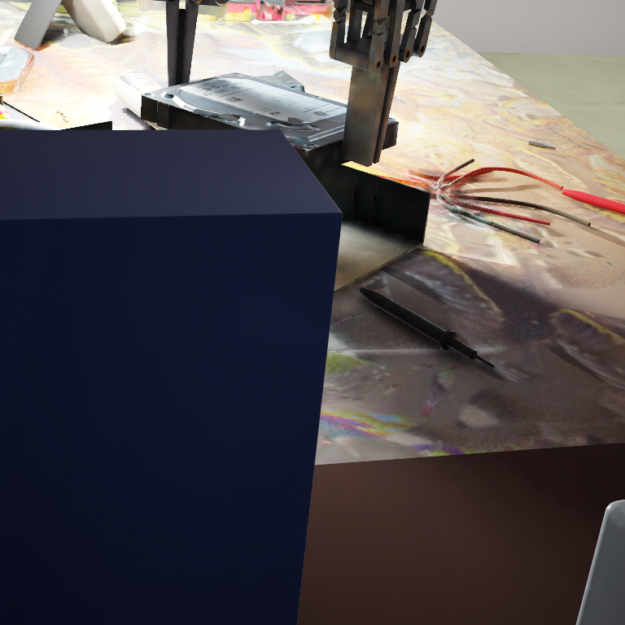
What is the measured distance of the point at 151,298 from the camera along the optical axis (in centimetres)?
31.6

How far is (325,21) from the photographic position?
1341 mm

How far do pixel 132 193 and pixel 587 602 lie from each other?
0.590 feet

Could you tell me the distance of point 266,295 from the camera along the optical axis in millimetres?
325

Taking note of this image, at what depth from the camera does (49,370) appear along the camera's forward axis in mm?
318

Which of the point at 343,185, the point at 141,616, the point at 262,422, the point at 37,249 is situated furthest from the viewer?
the point at 343,185

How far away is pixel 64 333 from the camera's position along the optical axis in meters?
0.31

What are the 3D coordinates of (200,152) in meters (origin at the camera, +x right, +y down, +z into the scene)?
(-0.035, -0.050, 0.353)

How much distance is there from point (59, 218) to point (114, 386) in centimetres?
5.4

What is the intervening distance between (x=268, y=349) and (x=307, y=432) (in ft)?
0.11

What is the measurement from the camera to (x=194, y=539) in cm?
36.0

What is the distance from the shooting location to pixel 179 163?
342 millimetres

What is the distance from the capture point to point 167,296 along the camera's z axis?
0.32 metres

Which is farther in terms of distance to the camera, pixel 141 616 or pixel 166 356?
pixel 141 616

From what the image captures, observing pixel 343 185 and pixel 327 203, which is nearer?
pixel 327 203

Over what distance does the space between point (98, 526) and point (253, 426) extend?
57 millimetres

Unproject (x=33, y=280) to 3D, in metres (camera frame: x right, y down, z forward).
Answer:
(-0.074, -0.009, 0.304)
